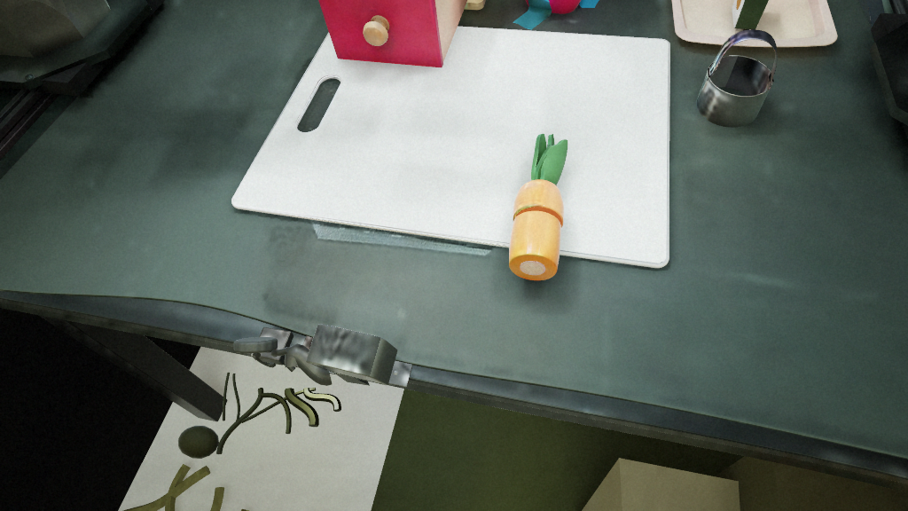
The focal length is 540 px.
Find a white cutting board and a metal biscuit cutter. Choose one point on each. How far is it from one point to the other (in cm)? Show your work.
White cutting board: pixel (609, 115), depth ≈ 48.6 cm
Metal biscuit cutter: pixel (723, 75), depth ≈ 49.3 cm
Gap in the image plane ≈ 11.3 cm
Depth gap = 49.3 - 48.6 = 0.7 cm
Distance = sqrt(gap in the image plane^2 + depth gap^2) = sqrt(11.3^2 + 0.7^2) = 11.3 cm
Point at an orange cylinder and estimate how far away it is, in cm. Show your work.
Location: (533, 233)
Opposite edges: (532, 280), (537, 211)
Size in the image = sqrt((537 - 532)^2 + (280 - 211)^2) = 69 px
Real size ≈ 5.0 cm
Distance = focal length * real size / size in the image = 540 * 5.0 / 69 = 39.1 cm
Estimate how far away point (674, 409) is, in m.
0.343
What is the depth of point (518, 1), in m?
0.608
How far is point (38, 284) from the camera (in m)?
0.439
